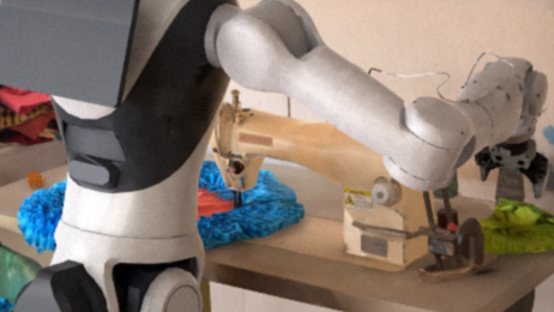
Relative to the camera, the bobbin winder at column 471, row 244 sits at a depth of 2.36 m.
As the crow flies, the surface at column 25, row 64 to the bobbin winder at column 471, row 244 is 0.82 m.
The distance between the camera and the surface at column 367, row 167 comes out to 2.39 m.
The camera is separated from the surface at column 25, row 64 by 2.09 m.
